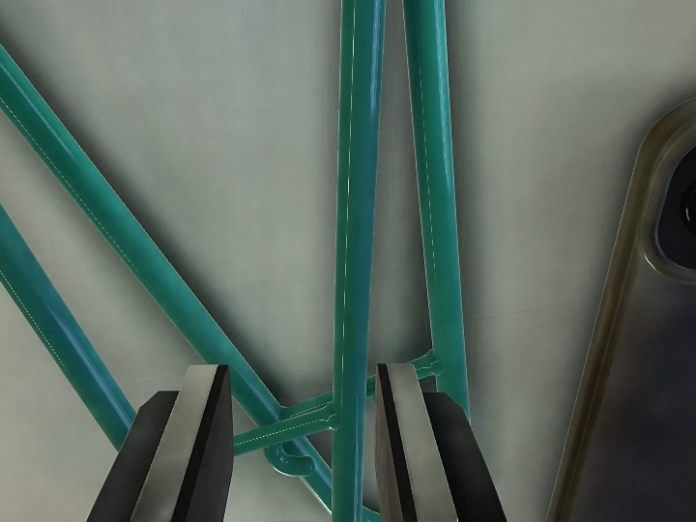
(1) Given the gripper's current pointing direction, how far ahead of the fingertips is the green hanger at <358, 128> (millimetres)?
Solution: ~29 millimetres
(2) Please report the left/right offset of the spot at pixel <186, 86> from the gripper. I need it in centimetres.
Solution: 2.9 centimetres to the left
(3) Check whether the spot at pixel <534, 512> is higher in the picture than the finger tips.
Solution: nope
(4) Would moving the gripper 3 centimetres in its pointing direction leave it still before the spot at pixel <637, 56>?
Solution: yep
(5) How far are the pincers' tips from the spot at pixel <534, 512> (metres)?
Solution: ~0.122 metres
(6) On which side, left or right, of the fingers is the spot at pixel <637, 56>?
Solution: right
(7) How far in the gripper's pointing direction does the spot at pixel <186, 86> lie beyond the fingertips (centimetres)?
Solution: ~5.6 centimetres
